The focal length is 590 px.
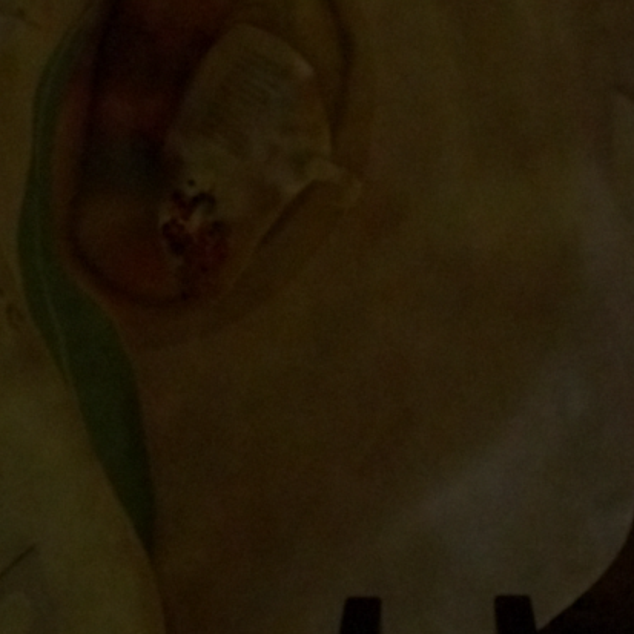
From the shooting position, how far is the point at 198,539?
35.7 cm

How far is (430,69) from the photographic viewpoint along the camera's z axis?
0.269 metres

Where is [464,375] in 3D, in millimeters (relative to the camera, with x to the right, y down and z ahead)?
(64, 21, 258)

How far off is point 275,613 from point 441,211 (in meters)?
0.182

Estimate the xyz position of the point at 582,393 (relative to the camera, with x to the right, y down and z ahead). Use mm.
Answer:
(90, 23, 200)

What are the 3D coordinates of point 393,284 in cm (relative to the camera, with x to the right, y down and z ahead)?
(4.6, -2.2, 33.7)

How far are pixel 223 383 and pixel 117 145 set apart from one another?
0.175 metres

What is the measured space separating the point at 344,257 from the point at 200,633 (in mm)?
201

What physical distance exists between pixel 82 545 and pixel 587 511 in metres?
0.154

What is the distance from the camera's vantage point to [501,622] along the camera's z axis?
13.0cm

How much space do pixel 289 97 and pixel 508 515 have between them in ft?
0.845

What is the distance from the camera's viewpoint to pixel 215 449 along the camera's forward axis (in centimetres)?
39.6

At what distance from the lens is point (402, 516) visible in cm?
27.0

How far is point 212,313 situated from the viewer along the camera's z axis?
47.8 centimetres

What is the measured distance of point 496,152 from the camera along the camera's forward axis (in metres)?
0.230

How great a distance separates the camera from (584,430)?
20.2 cm

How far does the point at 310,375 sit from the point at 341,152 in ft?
0.523

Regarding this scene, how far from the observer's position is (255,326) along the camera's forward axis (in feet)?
1.479
